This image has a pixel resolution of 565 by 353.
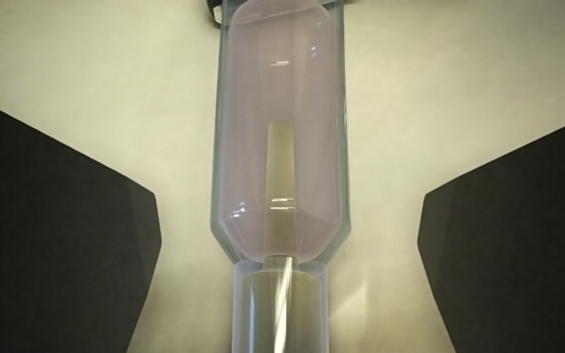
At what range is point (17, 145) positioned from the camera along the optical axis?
5.1 cm

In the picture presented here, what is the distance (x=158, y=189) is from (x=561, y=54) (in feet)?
0.400

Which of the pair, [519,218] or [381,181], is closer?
[519,218]

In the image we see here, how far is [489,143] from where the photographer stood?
15.5 cm

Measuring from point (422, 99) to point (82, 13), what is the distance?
10.1 centimetres

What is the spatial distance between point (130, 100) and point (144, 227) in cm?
7.2

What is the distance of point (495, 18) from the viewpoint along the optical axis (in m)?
0.168

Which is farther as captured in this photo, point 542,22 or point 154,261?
point 542,22

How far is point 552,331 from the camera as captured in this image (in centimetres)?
5.7

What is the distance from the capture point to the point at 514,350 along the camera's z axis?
6.5 centimetres

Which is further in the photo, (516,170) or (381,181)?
(381,181)

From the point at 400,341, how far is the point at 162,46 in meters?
0.104

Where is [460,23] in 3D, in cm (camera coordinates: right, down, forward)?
(5.3, -4.6, 16.7)

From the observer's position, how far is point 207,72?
160mm

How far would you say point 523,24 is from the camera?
0.548 feet

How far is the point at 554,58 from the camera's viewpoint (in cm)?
16.3

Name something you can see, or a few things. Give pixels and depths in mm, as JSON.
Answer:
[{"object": "small translucent bottle", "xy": [297, 174], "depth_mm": 117}]

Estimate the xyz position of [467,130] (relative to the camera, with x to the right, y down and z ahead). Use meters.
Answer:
(0.052, -0.013, 0.156)
